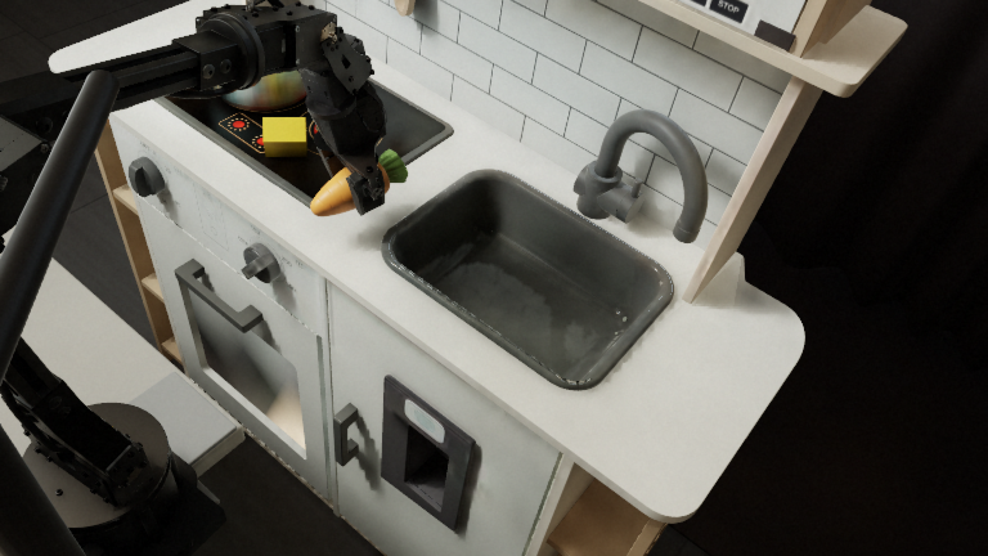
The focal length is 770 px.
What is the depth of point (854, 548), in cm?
116.2
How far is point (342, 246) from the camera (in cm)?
69.7
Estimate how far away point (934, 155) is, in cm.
131.9
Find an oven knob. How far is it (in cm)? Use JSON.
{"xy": [259, 258], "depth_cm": 73.8}
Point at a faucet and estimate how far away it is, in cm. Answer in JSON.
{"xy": [603, 202], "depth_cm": 74.1}
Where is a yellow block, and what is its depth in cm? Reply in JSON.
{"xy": [287, 129], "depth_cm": 74.4}
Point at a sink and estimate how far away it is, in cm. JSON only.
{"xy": [533, 308], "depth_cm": 75.4}
